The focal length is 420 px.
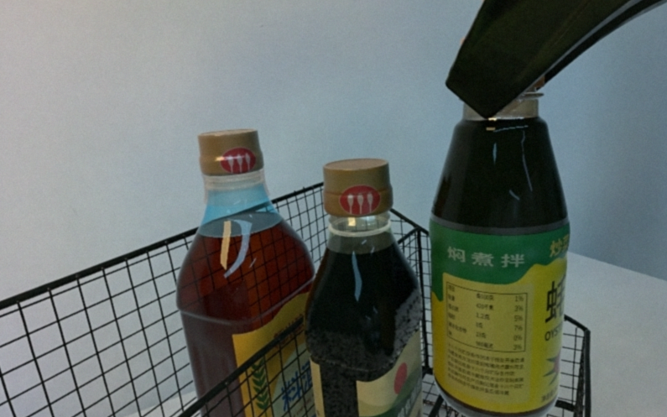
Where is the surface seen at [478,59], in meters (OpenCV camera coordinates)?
(0.050, -0.050, 0.140)

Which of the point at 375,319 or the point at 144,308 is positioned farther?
the point at 144,308

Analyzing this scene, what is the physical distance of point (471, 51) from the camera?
141mm

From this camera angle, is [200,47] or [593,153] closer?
[200,47]

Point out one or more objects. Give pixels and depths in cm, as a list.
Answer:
- small dark seasoning bottle (477, 338): 15.9 cm
- dark vinegar seasoning bottle (372, 349): 18.8 cm
- black wire rack (206, 398): 18.2 cm

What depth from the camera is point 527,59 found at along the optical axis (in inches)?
5.19

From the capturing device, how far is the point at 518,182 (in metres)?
0.145

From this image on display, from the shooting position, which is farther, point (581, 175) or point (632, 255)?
point (632, 255)

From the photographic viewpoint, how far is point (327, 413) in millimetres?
214

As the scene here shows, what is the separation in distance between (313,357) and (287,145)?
32.1 centimetres

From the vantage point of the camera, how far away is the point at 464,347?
164mm

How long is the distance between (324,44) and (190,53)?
0.149 meters

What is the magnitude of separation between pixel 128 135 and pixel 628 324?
2.095 feet

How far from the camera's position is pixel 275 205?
49.8 centimetres

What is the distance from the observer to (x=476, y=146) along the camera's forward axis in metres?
0.151

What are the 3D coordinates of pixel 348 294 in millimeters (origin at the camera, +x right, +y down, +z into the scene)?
(7, 39, 191)

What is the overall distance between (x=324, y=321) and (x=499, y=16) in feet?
0.472

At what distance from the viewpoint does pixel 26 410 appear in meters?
0.424
